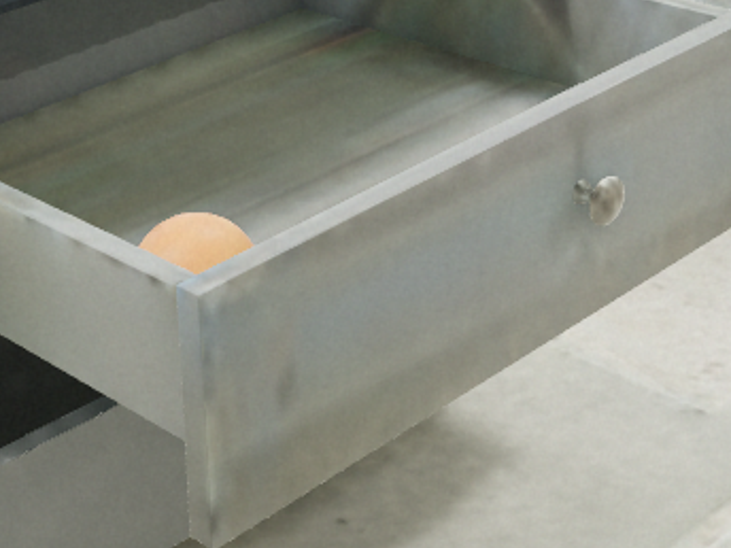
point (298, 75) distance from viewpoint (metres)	1.48
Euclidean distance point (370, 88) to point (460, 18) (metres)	0.10
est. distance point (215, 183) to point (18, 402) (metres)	0.34
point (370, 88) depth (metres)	1.45
